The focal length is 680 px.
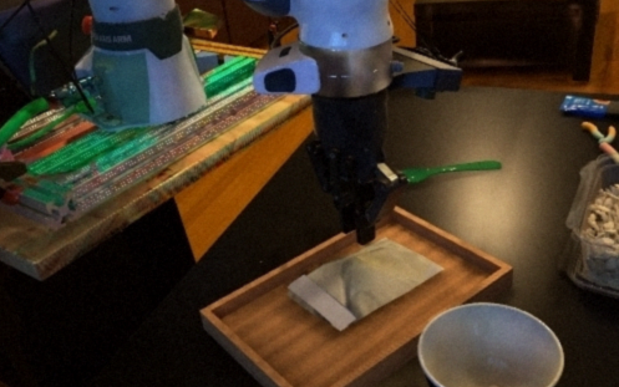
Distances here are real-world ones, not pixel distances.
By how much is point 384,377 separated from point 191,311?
0.753 ft

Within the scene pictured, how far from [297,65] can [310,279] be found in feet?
0.75

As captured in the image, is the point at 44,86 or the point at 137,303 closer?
the point at 44,86

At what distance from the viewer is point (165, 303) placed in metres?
0.75

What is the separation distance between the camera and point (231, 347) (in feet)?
2.15

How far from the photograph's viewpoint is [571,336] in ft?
2.08

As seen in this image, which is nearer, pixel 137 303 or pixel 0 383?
pixel 137 303

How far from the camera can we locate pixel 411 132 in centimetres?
103.2

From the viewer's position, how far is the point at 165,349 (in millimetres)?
685

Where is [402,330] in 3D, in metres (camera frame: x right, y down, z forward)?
(0.091, 0.133, 0.656)

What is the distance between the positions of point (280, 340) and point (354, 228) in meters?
0.16

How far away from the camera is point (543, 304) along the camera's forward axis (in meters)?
0.68

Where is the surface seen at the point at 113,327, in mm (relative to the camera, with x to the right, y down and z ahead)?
(-414, 286, 1456)

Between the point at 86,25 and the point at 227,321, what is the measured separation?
50.5 centimetres

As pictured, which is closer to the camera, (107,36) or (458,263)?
(458,263)

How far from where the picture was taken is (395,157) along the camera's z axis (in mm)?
970

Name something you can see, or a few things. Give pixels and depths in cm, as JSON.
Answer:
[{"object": "wooden tray wall", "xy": [253, 360], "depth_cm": 62.2}, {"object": "clear plastic packaging", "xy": [573, 254], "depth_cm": 72.2}, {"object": "folded napkin", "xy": [356, 295], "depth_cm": 68.3}]

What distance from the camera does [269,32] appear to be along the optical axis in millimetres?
1210
